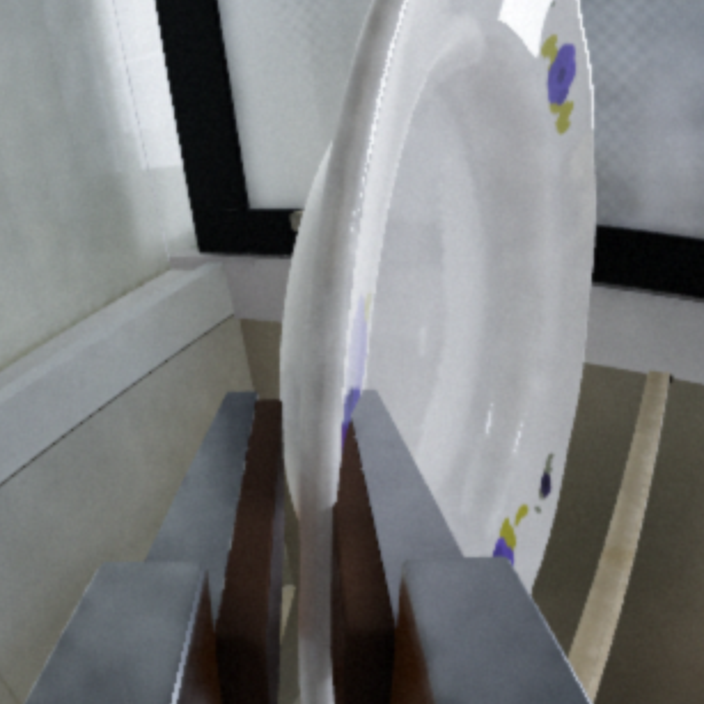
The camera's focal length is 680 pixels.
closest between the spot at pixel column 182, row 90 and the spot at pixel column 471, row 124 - the spot at pixel column 471, row 124
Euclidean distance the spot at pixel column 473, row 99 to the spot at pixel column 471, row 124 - 0.3 inches
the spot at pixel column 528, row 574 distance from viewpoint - 8.0 inches
